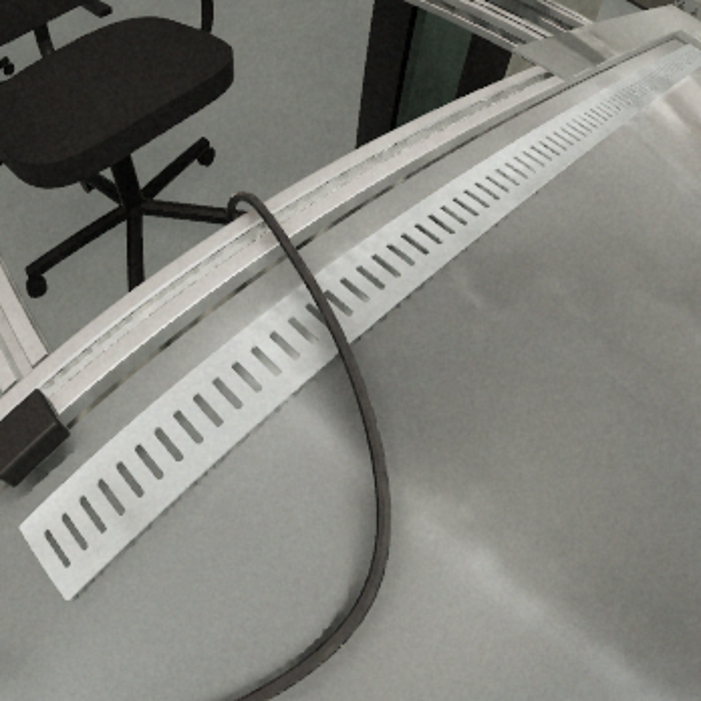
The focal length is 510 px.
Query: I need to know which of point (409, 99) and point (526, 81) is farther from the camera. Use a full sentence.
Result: Of point (409, 99) and point (526, 81), the camera is farther from point (409, 99).
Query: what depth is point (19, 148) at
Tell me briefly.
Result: The depth of point (19, 148) is 27.5 inches.
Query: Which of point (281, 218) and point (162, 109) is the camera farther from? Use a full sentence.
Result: Between point (281, 218) and point (162, 109), the more distant from the lens is point (162, 109).
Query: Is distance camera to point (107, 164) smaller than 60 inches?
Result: yes
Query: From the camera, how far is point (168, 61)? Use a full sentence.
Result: The distance from the camera to point (168, 61) comes out to 32.8 inches.
